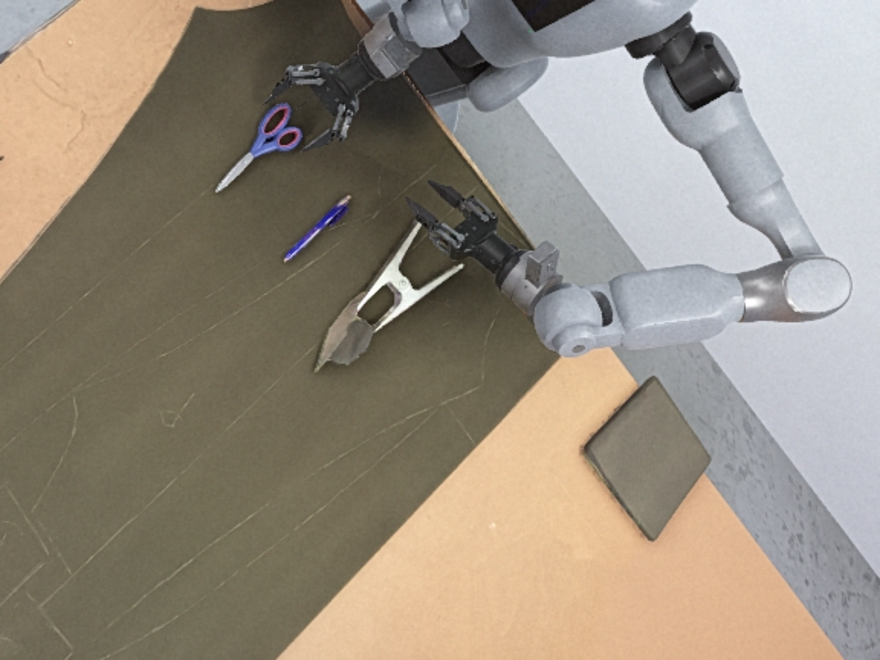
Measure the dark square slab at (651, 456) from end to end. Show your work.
Real size ≈ 18.8 cm
Edges: (615, 411), (684, 499)
Size in the image = √((684 − 615)² + (499 − 411)²) = 112 px
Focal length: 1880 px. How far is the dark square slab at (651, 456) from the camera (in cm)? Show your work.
Depth = focal length × real size / size in the image = 1880 × 18.8 / 112 = 315.6 cm
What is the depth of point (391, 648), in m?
2.806
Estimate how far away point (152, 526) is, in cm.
266.2
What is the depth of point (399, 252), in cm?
286.3
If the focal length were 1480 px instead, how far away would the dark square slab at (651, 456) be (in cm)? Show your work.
Depth = focal length × real size / size in the image = 1480 × 18.8 / 112 = 248.4 cm
